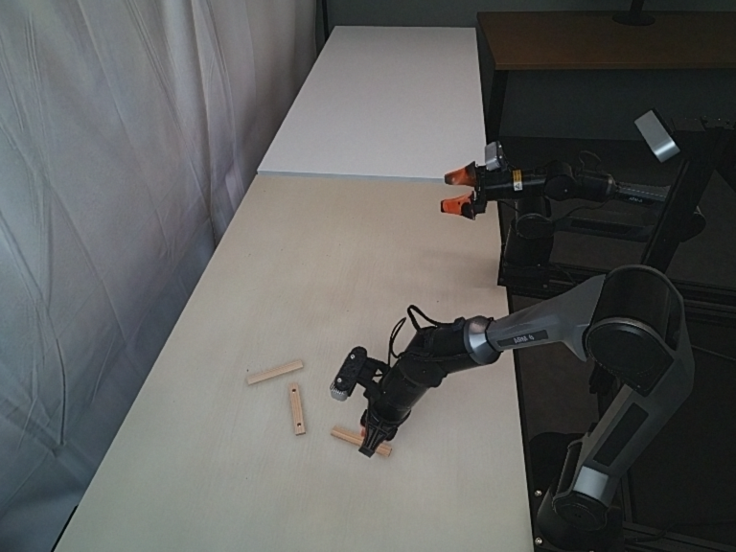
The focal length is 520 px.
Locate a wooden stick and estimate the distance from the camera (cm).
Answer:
[298, 423], 90.7 cm

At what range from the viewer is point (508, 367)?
3.257 feet

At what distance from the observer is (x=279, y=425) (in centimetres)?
91.2

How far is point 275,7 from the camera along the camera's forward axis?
79.05 inches

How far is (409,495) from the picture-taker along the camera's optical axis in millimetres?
813

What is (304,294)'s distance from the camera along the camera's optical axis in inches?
45.50

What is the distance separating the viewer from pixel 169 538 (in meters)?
0.774

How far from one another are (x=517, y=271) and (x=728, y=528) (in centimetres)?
57.9

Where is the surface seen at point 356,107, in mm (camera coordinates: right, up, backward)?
(-43, 600, -1854)

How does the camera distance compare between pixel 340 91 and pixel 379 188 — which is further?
pixel 340 91

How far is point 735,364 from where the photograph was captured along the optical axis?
1.013m

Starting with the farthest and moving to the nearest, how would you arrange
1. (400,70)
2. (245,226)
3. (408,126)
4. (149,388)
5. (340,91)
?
1. (400,70)
2. (340,91)
3. (408,126)
4. (245,226)
5. (149,388)

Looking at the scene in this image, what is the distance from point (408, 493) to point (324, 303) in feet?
1.487

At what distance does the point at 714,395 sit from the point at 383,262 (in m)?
0.708

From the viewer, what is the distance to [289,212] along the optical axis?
4.574 ft

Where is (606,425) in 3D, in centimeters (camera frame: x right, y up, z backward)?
(26.0, -16.3, -56.8)

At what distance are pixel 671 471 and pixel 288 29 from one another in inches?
81.36

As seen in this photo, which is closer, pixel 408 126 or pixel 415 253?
pixel 415 253
